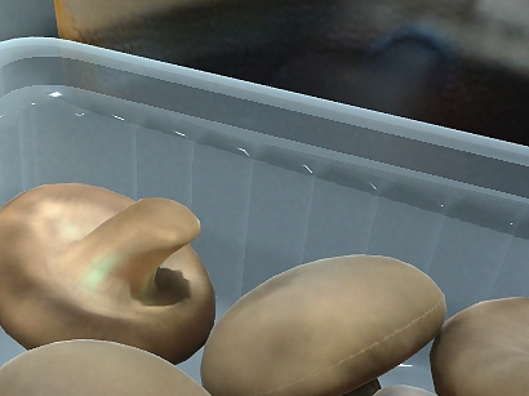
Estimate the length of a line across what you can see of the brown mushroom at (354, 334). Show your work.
Actual span ~ 4.0 cm
Edges: (202, 355), (443, 322)
Apparent span = sqrt((443 - 202)**2 + (355 - 322)**2) = 243 px
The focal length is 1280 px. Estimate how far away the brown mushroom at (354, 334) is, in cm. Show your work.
Depth = focal length * actual span / apparent span = 1280 * 4.0 / 243 = 21.1 cm
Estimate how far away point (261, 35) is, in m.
0.293
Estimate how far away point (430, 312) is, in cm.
20.6
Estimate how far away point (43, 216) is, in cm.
23.9
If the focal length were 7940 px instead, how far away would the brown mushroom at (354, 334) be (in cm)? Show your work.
Depth = focal length * actual span / apparent span = 7940 * 4.0 / 243 = 130.7 cm
